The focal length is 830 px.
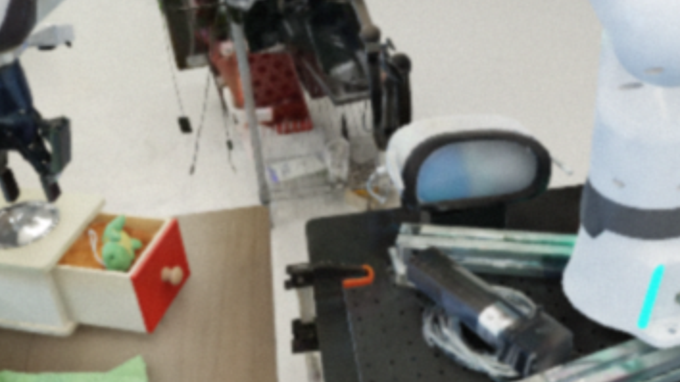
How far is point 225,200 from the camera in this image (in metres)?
2.513

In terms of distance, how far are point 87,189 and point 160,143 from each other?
12.73 inches

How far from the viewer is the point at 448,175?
1.004 m

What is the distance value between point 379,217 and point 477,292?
10.93 inches

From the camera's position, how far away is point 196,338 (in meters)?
0.978

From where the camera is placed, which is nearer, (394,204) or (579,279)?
(579,279)

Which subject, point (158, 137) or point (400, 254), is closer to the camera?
point (400, 254)

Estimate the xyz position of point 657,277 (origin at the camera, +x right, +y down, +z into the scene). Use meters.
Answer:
(0.300, 0.082, 0.780)

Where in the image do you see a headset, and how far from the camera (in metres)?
(510, 158), 1.010 metres

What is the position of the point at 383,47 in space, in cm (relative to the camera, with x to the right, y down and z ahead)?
(5.5, -18.5, 107.3)

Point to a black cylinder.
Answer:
(492, 313)

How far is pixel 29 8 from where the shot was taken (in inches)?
28.25

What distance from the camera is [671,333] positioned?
81.8 centimetres

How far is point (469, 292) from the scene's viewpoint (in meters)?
0.892

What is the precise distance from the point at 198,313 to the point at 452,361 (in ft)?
1.056

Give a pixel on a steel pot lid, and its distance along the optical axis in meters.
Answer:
[0,225], 1.009 meters

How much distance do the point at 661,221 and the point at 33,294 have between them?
2.295 ft

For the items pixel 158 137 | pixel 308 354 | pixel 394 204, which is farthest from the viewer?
pixel 158 137

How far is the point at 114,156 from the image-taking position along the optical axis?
9.154ft

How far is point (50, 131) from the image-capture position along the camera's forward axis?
900mm
